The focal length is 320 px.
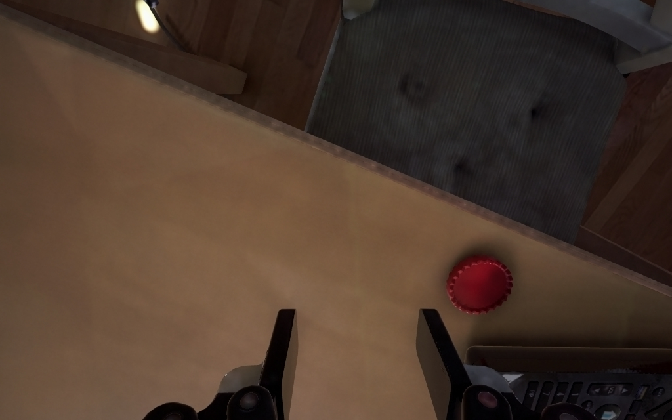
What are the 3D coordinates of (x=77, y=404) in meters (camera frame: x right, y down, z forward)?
(-0.155, 0.117, 0.193)

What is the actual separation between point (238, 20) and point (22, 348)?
0.802 meters

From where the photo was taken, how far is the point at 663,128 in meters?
0.882

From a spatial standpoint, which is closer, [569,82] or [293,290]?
[293,290]

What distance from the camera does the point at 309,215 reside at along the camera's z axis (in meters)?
0.155

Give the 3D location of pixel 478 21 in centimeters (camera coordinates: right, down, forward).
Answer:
(15.8, -21.0, 35.8)

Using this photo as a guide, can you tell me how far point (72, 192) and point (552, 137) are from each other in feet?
1.566

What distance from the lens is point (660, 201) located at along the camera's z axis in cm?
95.5

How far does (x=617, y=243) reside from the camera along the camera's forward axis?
99.8cm

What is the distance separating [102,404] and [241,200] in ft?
0.525

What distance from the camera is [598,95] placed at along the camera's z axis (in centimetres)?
38.7

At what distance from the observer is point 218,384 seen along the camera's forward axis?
0.190 m

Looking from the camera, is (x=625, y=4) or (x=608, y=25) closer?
(x=625, y=4)

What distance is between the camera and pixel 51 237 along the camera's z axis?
6.14 inches

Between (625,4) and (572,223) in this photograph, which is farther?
(572,223)

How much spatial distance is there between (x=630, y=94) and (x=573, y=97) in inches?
27.44

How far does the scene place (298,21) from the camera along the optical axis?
77.7 centimetres
